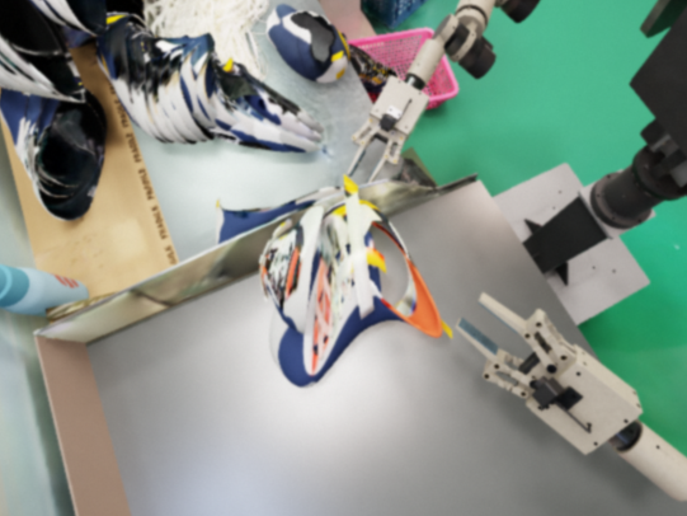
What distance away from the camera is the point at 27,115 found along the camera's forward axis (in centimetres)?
78.6

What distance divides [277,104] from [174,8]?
45.1cm

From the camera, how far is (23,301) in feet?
2.191

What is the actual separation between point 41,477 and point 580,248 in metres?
1.139

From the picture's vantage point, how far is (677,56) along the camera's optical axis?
503 millimetres

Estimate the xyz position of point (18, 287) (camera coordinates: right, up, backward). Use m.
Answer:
(-0.458, -0.040, -0.647)

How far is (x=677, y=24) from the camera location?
0.481 meters

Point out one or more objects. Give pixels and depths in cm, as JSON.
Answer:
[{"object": "orange lined shoe", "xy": [354, 295], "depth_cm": 67.1}, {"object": "shoe uppers", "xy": [18, 45], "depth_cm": 77.9}]

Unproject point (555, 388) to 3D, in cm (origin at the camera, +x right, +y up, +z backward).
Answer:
(21.8, -13.2, -39.3)

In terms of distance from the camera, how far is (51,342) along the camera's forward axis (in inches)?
27.36

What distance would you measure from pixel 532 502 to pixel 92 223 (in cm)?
94.4

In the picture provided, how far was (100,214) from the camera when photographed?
0.843m

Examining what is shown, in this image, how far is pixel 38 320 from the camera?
766 mm

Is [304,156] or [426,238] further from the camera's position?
[304,156]

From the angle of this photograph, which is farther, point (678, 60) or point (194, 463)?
point (194, 463)

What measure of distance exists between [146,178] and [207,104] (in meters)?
0.241

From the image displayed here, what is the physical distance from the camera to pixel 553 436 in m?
0.686
